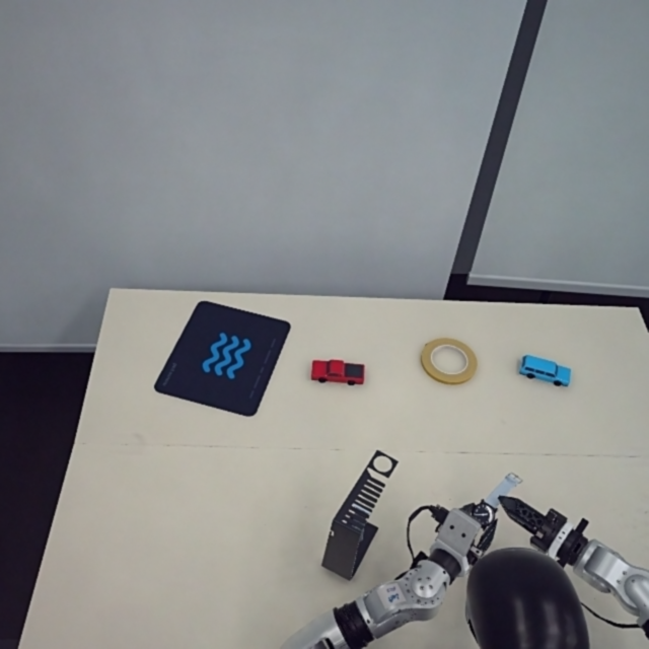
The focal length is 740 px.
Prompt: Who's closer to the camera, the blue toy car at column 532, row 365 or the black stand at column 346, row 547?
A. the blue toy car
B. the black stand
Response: B

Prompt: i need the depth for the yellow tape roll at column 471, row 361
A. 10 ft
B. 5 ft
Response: B

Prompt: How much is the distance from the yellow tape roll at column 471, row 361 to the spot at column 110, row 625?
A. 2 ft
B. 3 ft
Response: B

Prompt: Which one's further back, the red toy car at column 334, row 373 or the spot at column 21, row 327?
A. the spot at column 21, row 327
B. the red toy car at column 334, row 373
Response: A

